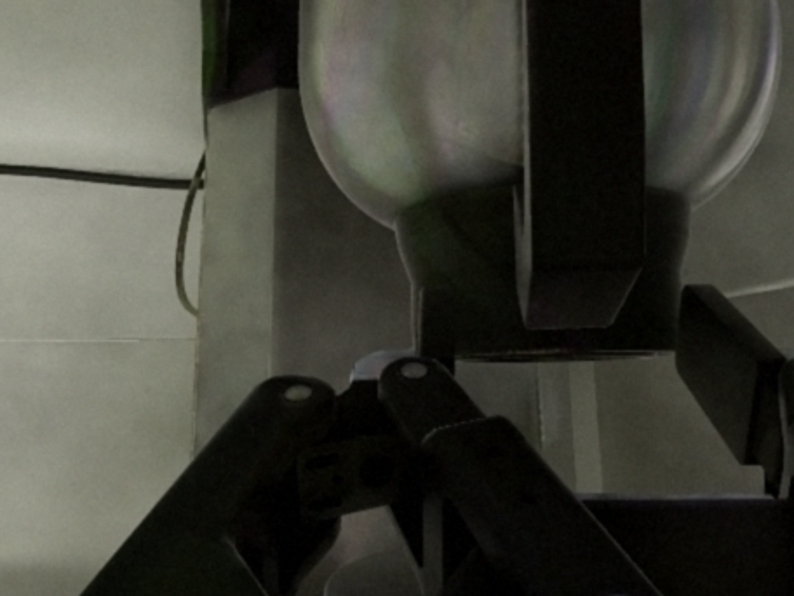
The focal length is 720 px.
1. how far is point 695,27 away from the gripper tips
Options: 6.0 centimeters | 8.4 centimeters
8.4 centimeters
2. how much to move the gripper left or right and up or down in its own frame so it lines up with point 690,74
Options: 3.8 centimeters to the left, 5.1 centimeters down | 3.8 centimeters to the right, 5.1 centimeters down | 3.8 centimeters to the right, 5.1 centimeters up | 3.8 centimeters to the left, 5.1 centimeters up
3.8 centimeters to the right, 5.1 centimeters up
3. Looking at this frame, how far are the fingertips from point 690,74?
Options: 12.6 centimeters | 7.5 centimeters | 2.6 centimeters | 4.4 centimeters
7.5 centimeters
